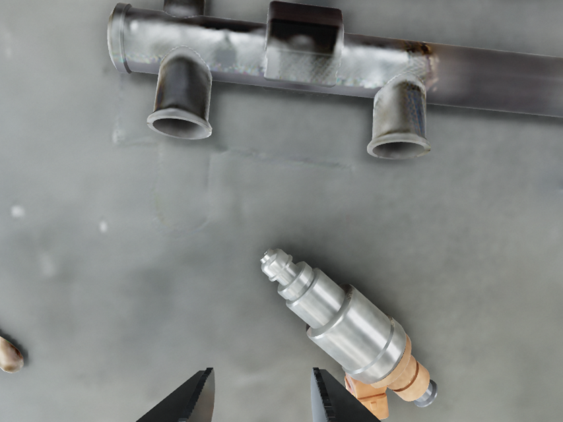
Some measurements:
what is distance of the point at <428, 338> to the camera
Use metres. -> roughly 0.155 metres
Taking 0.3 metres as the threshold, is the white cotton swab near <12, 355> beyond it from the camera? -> nope
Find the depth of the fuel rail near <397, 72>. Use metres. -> roughly 0.116 metres
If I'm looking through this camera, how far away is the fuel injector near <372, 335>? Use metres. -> roughly 0.128 metres
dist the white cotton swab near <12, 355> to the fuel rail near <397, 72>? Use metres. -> roughly 0.158 metres
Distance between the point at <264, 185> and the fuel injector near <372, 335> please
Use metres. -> roughly 0.061 metres
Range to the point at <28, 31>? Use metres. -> roughly 0.126 metres
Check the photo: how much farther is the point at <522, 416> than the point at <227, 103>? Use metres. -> roughly 0.030 metres
